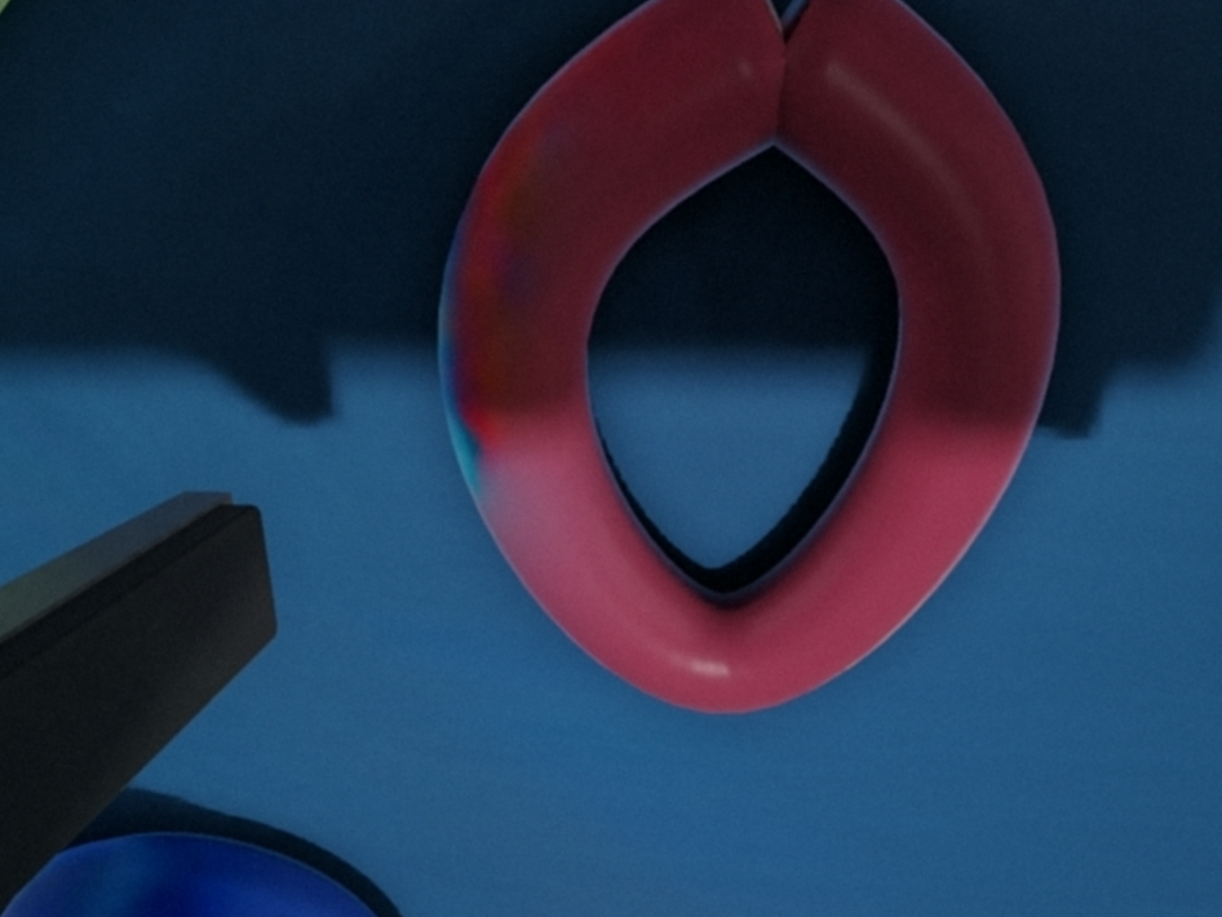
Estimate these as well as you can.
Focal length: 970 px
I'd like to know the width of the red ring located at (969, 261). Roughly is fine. About 7 cm, judging by the image.
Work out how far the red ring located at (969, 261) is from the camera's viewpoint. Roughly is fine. About 9 cm from the camera.
